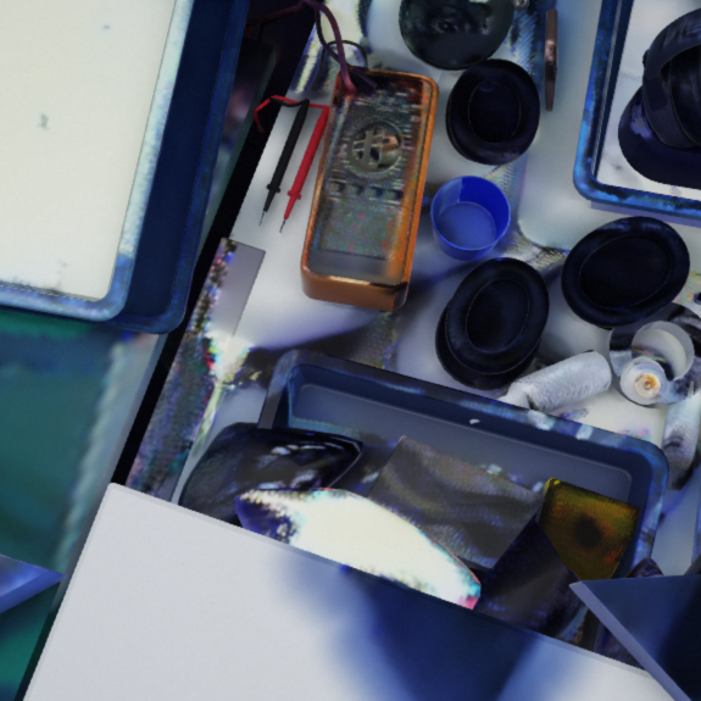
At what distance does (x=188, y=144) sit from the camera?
99.7 centimetres

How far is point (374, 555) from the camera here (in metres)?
0.793

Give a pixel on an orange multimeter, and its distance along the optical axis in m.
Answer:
(383,157), 0.929 m

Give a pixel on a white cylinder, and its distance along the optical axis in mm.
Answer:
(571, 384), 904 mm

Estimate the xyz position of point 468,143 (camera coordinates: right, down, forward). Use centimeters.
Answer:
(9.8, -17.3, 94.4)

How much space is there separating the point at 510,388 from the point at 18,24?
1.700 feet

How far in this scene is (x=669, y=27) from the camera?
2.729 feet

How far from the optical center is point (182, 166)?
99.2 cm

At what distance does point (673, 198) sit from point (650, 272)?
0.063 meters

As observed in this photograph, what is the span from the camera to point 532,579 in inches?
31.82

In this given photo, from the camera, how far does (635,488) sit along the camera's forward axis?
0.896 m

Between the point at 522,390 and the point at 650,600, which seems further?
the point at 522,390

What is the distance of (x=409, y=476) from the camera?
816 millimetres

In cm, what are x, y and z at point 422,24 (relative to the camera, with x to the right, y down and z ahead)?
(6.4, -28.9, 101.0)

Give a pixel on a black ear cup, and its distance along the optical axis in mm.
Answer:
(485, 327), 924 mm

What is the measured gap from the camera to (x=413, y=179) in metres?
0.927

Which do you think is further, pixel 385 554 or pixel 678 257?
pixel 678 257

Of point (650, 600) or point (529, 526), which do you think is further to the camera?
point (529, 526)

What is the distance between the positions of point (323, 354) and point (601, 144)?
0.311 meters

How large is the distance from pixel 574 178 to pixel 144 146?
351 mm
